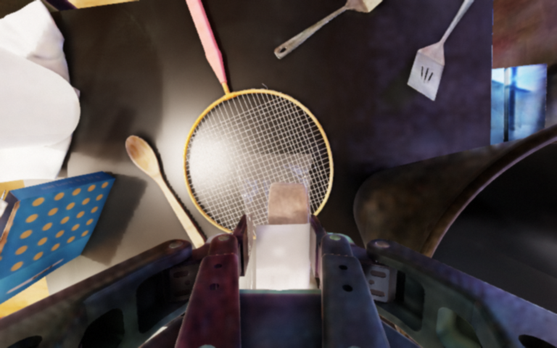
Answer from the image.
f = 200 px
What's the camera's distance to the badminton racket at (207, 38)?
approximately 13.9 inches

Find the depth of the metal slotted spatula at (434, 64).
approximately 14.0 inches

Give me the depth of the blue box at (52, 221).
approximately 12.5 inches

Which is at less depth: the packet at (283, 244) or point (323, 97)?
the packet at (283, 244)

